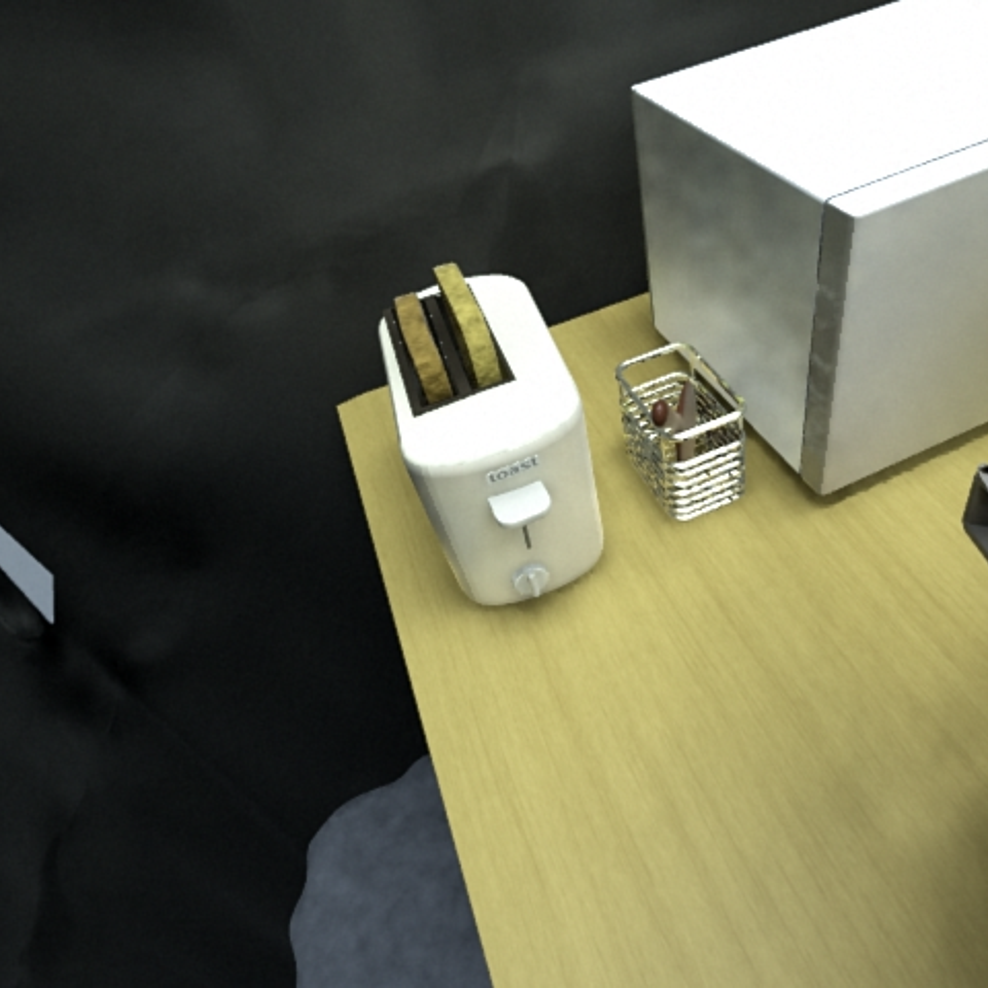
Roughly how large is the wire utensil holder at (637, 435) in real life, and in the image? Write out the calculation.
True size ~ 14.1 cm
Edges: (656, 350), (716, 509)
Apparent size = sqrt((716 - 656)**2 + (509 - 350)**2) = 170 px
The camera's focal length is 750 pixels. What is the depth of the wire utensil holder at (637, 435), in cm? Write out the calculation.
Depth = focal length * true size / apparent size = 750 * 14.1 / 170 = 62.2 cm
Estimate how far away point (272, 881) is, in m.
1.10
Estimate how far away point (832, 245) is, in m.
0.45
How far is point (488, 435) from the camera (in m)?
0.48
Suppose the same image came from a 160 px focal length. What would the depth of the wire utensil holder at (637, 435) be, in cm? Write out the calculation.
Depth = focal length * true size / apparent size = 160 * 14.1 / 170 = 13.3 cm
